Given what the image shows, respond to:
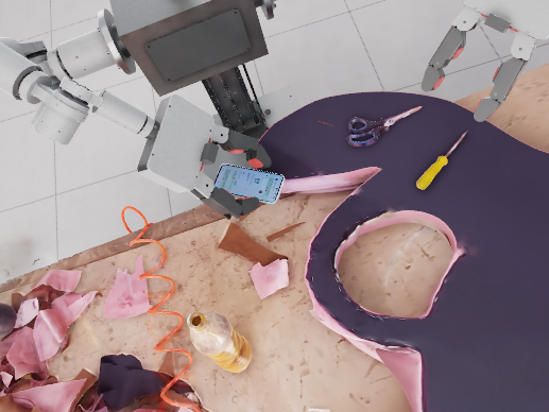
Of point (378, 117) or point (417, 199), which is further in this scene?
point (378, 117)

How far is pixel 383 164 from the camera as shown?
46.04 inches

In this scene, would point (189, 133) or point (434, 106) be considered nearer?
point (189, 133)

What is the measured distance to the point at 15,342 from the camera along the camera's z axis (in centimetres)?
122.9

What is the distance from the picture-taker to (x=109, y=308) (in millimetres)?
1251

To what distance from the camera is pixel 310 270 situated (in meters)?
1.107

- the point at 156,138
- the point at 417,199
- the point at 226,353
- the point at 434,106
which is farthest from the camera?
the point at 434,106

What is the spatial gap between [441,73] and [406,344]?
0.571 m

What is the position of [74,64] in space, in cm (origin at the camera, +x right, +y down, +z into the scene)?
(-48.7, -34.6, 116.1)

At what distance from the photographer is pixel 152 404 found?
45.13 inches

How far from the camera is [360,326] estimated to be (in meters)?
1.043

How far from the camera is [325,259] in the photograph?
3.644ft

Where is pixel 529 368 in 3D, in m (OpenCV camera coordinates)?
(0.492, 0.313, 0.959)

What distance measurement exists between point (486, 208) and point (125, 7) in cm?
94.7

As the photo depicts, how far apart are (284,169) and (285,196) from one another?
3.59 inches

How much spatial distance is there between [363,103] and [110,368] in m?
0.900

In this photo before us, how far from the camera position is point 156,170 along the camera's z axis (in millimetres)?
932

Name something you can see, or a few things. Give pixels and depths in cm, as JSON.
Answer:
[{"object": "clear plastic bottle", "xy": [213, 343], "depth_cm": 95.0}, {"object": "orange coiled air hose", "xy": [163, 341], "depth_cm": 118.5}, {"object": "dark handled scissors", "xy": [370, 129], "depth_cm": 120.3}]
